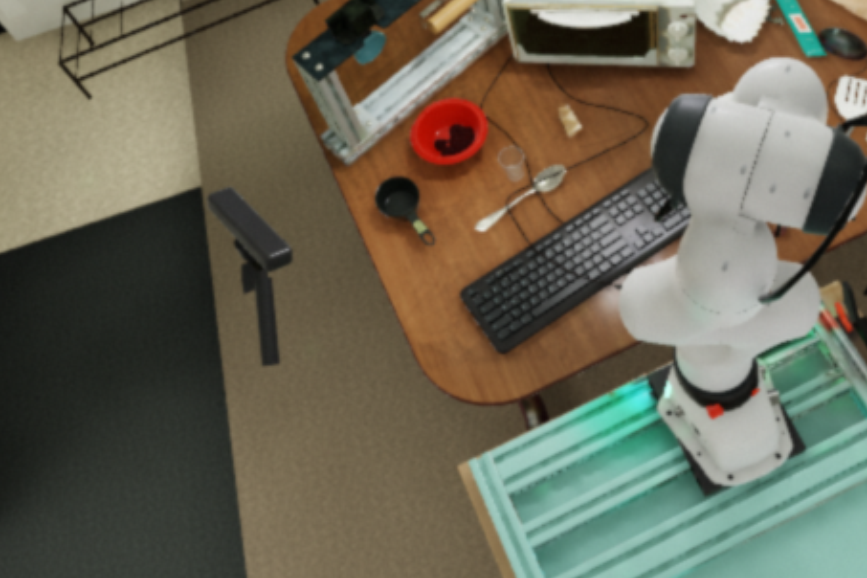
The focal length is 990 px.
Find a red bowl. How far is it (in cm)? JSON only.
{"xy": [448, 115], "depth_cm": 193.9}
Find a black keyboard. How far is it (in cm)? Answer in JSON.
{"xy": [607, 244], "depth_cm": 175.4}
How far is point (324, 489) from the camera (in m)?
2.38
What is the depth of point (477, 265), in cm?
178.9
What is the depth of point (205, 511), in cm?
240.3
